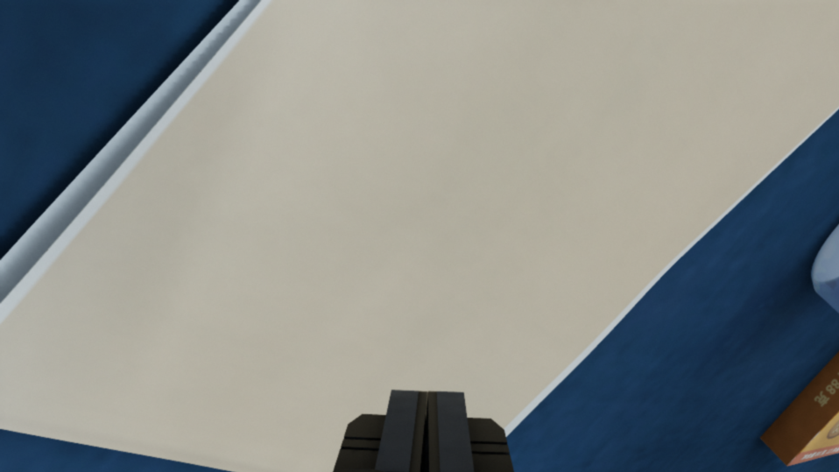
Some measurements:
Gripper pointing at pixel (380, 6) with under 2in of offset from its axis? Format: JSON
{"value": false}
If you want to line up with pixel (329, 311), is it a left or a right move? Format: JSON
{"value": "left"}
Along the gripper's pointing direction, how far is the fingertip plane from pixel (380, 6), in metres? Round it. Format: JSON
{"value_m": 0.05}
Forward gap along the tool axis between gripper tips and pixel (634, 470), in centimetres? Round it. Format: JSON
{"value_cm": 31}
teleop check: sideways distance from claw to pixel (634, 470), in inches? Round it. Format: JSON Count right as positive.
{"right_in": 5}
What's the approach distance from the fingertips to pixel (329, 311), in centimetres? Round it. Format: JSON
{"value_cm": 10}
